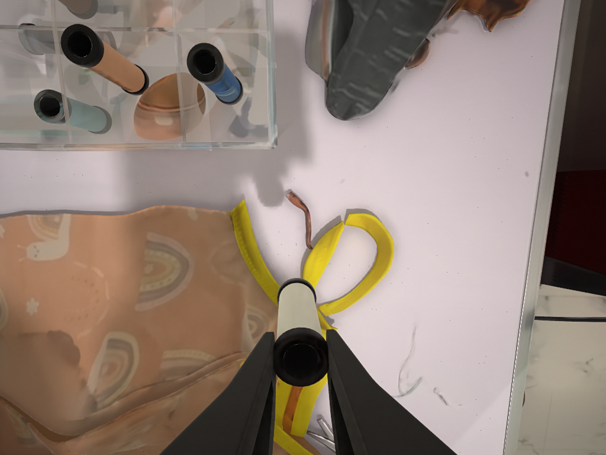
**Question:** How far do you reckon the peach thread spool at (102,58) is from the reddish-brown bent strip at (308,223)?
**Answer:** around 14.7 cm

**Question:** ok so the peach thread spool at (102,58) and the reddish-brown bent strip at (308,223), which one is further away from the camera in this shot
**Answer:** the reddish-brown bent strip

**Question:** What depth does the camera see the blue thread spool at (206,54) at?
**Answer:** around 16.1 cm

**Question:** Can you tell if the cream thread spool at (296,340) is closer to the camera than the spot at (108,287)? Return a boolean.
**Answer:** true

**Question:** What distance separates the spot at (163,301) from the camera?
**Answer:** around 22.1 cm

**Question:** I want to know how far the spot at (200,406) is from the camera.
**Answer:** around 22.7 cm

